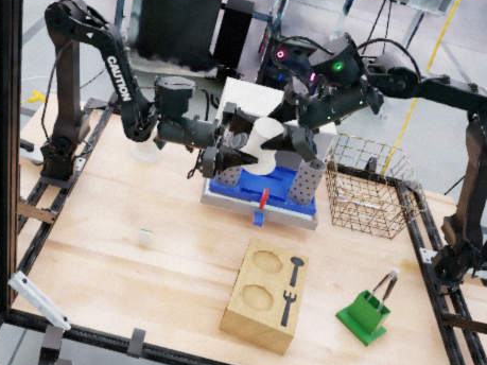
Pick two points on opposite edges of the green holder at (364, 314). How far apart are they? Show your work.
Actual size ≈ 8.9 cm
Edge pixels: (352, 302), (384, 334)
Size in the image = √((384 - 352)² + (334 - 302)²) = 45 px
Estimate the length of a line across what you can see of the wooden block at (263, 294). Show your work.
Actual size ≈ 12.9 cm
Edge pixels: (234, 284), (300, 307)
Size in the image = √((300 - 234)² + (307 - 284)²) = 70 px
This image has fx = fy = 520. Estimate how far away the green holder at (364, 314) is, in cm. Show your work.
Depth = focal length × actual size / size in the image = 520 × 8.9 / 45 = 102.8 cm
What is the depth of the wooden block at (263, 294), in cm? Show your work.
Depth = focal length × actual size / size in the image = 520 × 12.9 / 70 = 95.8 cm
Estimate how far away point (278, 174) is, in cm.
131.6
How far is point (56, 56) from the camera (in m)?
0.984
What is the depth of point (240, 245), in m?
1.168
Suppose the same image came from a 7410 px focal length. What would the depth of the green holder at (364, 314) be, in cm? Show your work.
Depth = focal length × actual size / size in the image = 7410 × 8.9 / 45 = 1465.5 cm
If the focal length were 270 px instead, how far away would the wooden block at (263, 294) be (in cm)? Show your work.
Depth = focal length × actual size / size in the image = 270 × 12.9 / 70 = 49.8 cm
